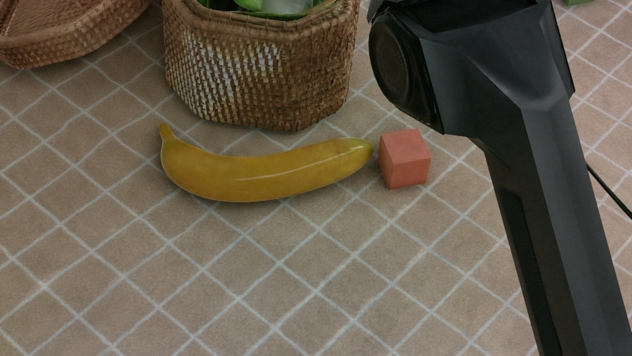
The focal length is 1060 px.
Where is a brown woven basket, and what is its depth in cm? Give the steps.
Position in the image: (314, 67)
Edges: (165, 66), (351, 66)
Apparent span = 351 - 165 = 186 px
Real span ~ 16.6 cm
Distance = focal length * real span / apparent span = 1060 * 16.6 / 186 = 94.6 cm
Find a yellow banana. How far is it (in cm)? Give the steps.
Position in the image: (203, 180)
Edges: (161, 159), (351, 174)
Apparent span = sqrt((351 - 161)**2 + (174 - 159)**2) = 191 px
Real span ~ 16.0 cm
Distance = focal length * real span / apparent span = 1060 * 16.0 / 191 = 88.8 cm
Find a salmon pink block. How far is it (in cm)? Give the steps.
Position in the image: (402, 152)
Edges: (399, 131), (409, 186)
Apparent span = sqrt((409 - 399)**2 + (186 - 131)**2) = 56 px
Real span ~ 4.8 cm
Distance = focal length * real span / apparent span = 1060 * 4.8 / 56 = 90.9 cm
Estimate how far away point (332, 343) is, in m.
0.80
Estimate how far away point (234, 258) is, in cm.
84.7
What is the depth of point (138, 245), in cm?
85.0
